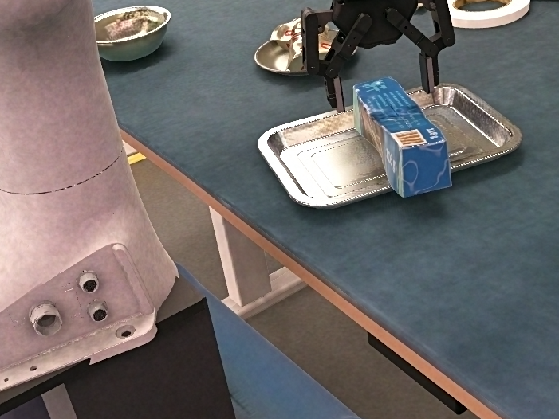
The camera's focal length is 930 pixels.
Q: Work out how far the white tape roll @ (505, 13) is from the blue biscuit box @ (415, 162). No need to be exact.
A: 47 cm
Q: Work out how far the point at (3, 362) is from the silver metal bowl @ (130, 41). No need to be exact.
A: 62 cm
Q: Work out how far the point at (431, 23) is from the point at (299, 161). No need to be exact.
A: 38 cm
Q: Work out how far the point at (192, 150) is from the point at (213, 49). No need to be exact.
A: 29 cm
